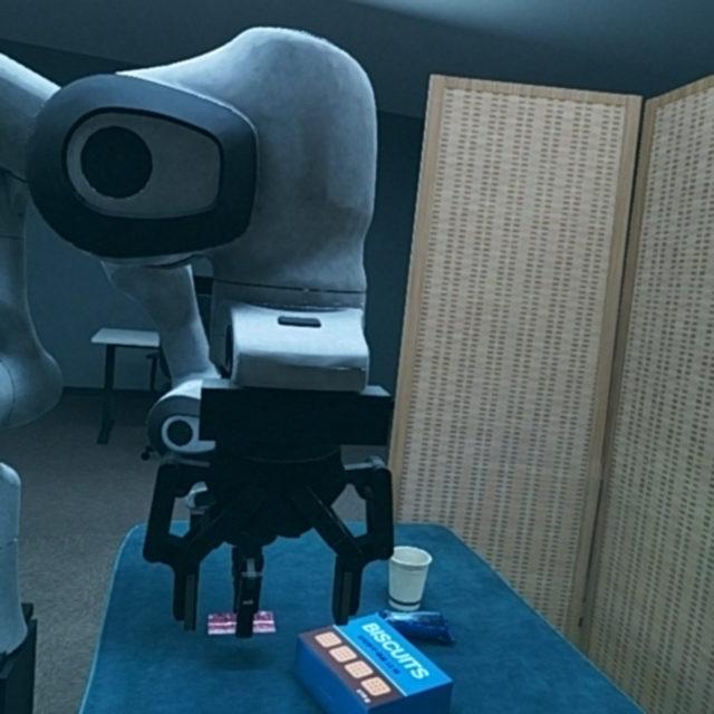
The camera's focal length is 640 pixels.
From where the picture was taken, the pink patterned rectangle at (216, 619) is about 87.4cm away.
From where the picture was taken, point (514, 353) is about 144.8cm away.
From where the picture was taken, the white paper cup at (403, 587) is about 105.5cm away.
